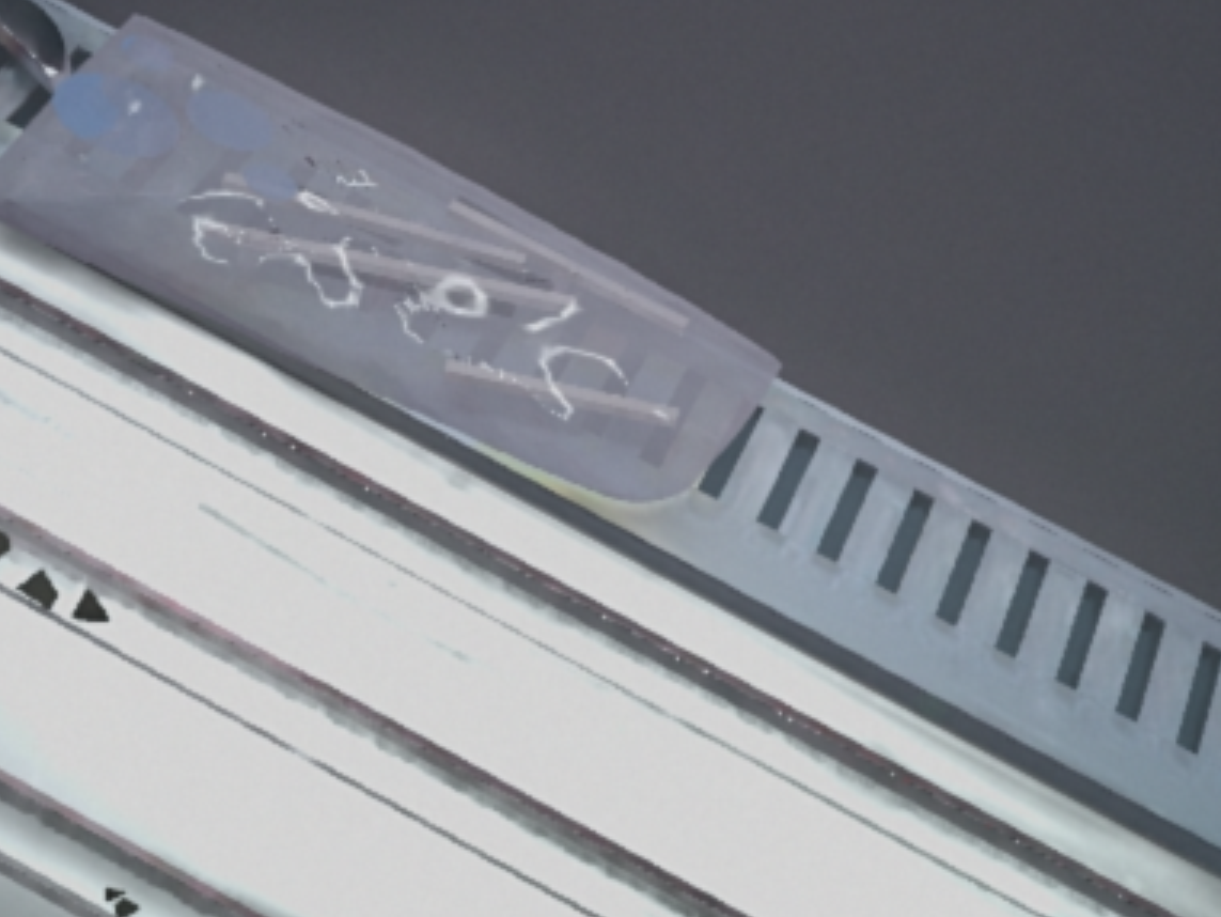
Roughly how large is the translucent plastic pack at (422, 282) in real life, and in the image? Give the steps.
Actual size ≈ 12.5 cm
Opposite edges: (45, 106), (740, 430)
Size in pixels = √((740 - 45)² + (430 - 106)²) = 767 px
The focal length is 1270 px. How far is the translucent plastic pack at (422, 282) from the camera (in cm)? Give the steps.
Distance from the camera = focal length · actual size / size in pixels = 1270 · 12.5 / 767 = 20.7 cm
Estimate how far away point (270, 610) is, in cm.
19.0
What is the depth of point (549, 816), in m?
0.186
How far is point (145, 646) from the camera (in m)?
0.193
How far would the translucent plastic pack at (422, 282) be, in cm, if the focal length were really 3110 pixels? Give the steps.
Distance from the camera = focal length · actual size / size in pixels = 3110 · 12.5 / 767 = 50.7 cm
